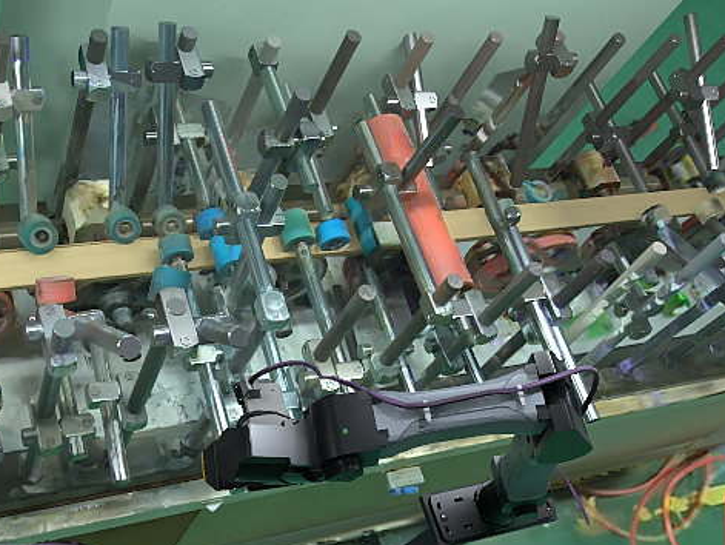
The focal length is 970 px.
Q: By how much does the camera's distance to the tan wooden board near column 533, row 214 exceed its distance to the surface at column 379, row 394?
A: 0.74 metres
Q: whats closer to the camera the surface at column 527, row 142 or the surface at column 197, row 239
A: the surface at column 197, row 239
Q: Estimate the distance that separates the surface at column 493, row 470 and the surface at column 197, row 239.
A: 0.55 metres
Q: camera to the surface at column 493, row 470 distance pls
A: 1.33 metres
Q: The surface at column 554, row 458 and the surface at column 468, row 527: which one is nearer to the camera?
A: the surface at column 554, row 458
